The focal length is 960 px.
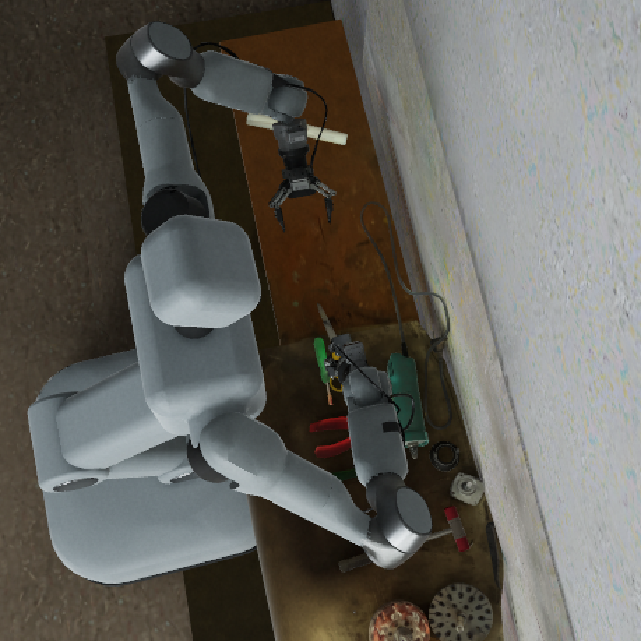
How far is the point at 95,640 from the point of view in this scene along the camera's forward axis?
2557mm

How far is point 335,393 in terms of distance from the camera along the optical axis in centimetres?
224.7

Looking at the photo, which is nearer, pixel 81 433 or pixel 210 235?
pixel 210 235

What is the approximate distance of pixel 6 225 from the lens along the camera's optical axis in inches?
115.01

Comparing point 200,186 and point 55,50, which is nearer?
point 200,186

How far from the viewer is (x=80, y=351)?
2803 millimetres

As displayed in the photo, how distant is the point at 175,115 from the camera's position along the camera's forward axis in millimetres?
1753

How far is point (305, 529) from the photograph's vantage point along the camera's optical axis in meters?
2.151

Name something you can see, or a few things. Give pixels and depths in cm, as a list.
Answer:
- grey bearing cover [474,488]: 215.1 cm
- grey disc [475,606]: 206.4 cm
- black ring [435,451]: 218.8 cm
- copper wound stator [404,619]: 205.7 cm
- red headed mallet [457,534]: 212.8 cm

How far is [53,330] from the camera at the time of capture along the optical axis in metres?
2.821

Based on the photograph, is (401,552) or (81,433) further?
(81,433)

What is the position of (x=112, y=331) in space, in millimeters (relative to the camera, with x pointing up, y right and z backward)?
(-33, -613, -2823)

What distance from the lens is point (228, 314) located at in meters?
1.386

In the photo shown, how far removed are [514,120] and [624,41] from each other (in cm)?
43.7

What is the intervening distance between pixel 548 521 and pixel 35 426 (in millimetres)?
1111

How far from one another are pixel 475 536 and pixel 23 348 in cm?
143.7

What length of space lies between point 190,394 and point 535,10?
0.783m

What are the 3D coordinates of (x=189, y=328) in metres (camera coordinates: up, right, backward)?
(-0.014, -0.212, -1.546)
